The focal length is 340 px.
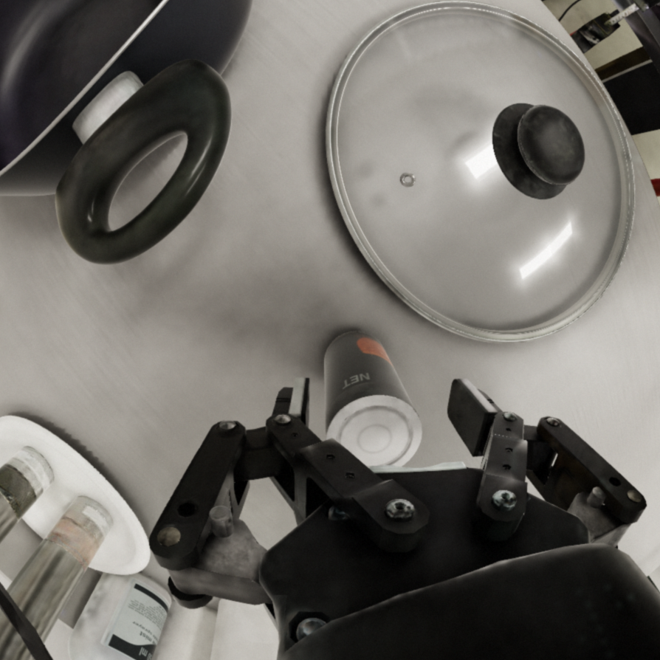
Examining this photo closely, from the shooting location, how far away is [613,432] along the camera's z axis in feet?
0.829

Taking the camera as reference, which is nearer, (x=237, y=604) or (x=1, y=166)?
(x=1, y=166)

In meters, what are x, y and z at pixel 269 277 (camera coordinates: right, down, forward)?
(-0.038, -0.032, 0.206)

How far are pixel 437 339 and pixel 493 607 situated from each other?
0.662 ft

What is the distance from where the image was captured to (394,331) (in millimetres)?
218

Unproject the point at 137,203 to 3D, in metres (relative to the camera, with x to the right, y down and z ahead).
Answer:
(-0.127, -0.085, 0.189)

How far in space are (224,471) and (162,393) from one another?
0.562ft

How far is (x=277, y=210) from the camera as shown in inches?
7.67

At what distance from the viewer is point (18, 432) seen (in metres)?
0.217

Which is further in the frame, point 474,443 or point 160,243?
point 160,243

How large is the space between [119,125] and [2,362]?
299 millimetres

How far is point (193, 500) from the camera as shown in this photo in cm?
7.1

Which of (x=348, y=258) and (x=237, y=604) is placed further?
(x=237, y=604)

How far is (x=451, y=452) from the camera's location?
0.246m

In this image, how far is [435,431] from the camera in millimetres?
240

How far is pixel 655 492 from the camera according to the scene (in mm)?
295

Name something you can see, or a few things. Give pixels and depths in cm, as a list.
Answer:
- spray bottle [117, 606]: 23.4 cm
- glass lid [418, 165]: 16.5 cm
- dark cylindrical container [346, 353]: 18.0 cm

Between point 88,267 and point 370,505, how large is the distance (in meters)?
0.240
